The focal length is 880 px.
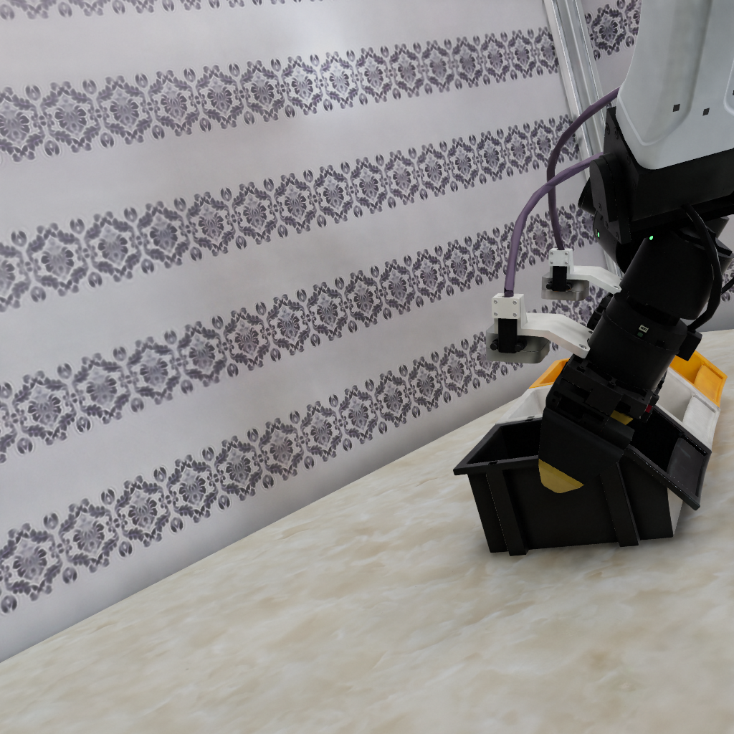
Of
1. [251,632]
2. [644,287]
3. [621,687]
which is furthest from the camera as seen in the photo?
[251,632]

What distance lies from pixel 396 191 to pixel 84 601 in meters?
0.627

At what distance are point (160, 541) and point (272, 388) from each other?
213mm

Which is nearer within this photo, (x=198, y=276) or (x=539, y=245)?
(x=198, y=276)

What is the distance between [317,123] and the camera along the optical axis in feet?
3.538

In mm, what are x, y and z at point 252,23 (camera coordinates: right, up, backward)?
(-133, 401, -1028)

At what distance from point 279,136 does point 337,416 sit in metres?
0.340

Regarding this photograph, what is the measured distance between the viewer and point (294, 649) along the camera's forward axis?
65.3cm

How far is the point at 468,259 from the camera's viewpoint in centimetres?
122.5

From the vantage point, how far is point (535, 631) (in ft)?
1.900

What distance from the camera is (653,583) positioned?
0.598 m

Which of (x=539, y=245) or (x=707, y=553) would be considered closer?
(x=707, y=553)

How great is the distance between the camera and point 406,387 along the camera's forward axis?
113.7 centimetres

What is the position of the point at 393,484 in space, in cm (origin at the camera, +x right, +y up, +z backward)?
(3.0, -13.3, -99.9)

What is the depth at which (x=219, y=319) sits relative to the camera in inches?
38.39

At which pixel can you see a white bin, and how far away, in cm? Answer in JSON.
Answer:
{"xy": [704, 409], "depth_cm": 82.3}

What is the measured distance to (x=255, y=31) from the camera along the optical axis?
1030 mm

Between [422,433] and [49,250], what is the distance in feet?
1.701
